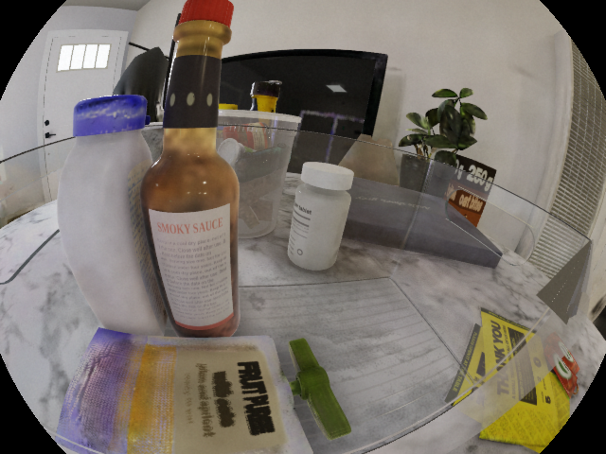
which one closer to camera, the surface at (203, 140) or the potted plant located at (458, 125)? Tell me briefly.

The nearer one is the surface at (203, 140).

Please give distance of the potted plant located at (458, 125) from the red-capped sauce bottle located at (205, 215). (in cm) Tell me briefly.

Roughly 69.2 centimeters in a straight line.

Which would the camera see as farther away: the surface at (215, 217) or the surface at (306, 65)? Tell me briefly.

the surface at (306, 65)

